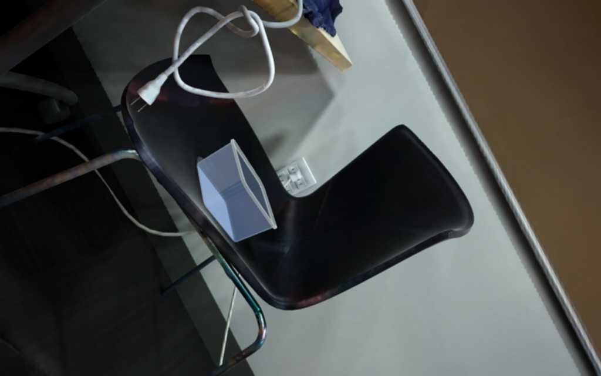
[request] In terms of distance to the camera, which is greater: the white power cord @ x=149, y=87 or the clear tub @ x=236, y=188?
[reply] clear tub
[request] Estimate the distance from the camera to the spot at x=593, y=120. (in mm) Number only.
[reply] 1129
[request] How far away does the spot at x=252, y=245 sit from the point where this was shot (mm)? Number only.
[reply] 938
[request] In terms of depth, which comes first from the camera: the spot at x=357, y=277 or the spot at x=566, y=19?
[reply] spot at x=357, y=277
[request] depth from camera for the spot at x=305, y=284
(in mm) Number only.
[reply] 833
